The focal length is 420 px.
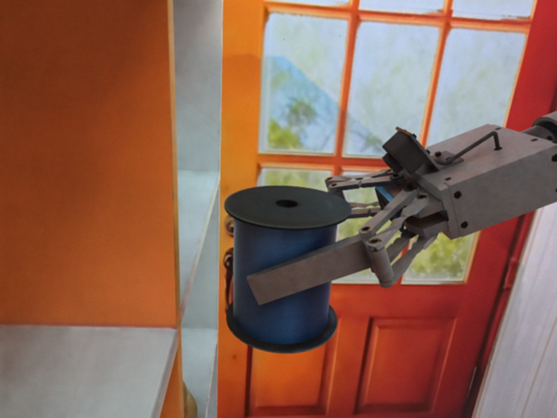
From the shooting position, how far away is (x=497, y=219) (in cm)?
28.3

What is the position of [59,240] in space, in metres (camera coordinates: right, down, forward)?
(-0.142, 0.021, 0.274)

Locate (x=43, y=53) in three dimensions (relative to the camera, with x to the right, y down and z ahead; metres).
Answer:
(-0.130, -0.086, 0.234)

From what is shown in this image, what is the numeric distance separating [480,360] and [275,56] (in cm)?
121.4

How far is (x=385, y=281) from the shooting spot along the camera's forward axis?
0.257 meters

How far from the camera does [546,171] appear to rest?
0.898 ft

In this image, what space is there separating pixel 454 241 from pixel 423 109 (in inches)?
16.42

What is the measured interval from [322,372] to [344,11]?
109.7 cm

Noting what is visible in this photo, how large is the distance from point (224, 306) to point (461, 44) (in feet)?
3.182

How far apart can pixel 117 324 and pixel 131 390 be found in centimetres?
6.5

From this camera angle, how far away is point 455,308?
1356 mm

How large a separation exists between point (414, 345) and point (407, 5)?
102.9cm

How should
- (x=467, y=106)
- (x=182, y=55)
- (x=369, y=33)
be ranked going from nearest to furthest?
(x=182, y=55) < (x=369, y=33) < (x=467, y=106)

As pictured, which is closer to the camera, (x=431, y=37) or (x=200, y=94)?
(x=200, y=94)

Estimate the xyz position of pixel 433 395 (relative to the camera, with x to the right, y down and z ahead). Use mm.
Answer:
(547, 660, 1488)

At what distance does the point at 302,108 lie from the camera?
1085 millimetres

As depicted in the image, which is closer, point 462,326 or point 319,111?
point 319,111

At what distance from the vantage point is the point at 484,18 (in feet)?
3.424

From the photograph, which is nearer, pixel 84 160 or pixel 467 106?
pixel 84 160

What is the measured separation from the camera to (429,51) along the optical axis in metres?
1.061

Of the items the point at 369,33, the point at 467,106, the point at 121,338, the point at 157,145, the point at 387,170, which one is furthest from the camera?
the point at 467,106

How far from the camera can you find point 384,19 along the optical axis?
1.027 metres

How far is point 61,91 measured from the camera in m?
0.242
